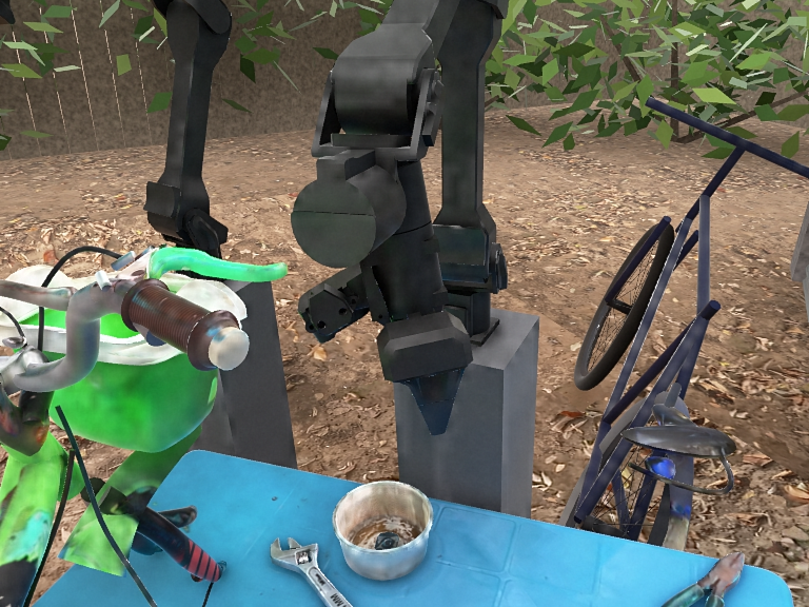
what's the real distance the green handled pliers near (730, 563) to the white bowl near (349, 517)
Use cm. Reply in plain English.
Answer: Close to 41 centimetres.
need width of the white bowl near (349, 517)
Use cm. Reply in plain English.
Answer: About 10 centimetres.
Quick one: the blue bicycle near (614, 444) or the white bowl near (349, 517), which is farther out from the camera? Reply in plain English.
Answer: Farther: the blue bicycle
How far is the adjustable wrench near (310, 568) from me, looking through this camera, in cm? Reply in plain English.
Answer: Its depth is about 74 centimetres.
